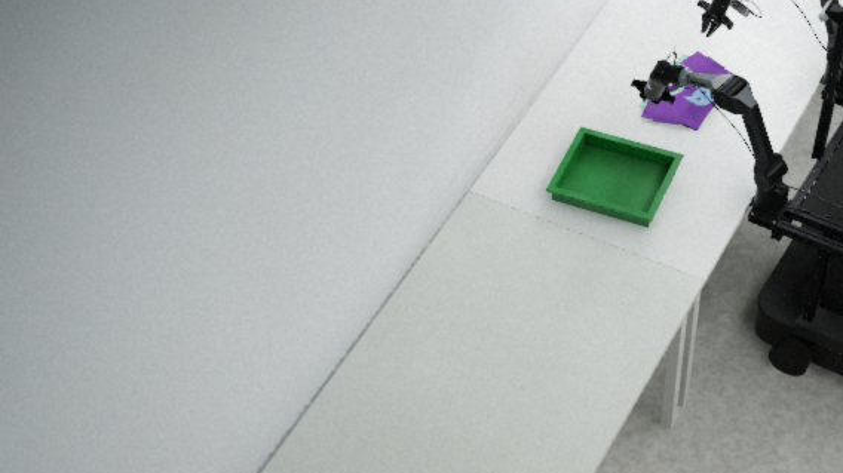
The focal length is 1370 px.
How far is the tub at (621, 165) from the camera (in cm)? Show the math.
True size ~ 34.4 cm
Edges: (561, 160), (666, 191)
Apparent size = sqrt((666 - 561)**2 + (191 - 160)**2) = 109 px
Distance = focal length * true size / apparent size = 1370 * 34.4 / 109 = 432.4 cm
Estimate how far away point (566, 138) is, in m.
4.401
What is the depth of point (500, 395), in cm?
382.8
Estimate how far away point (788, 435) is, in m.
4.569
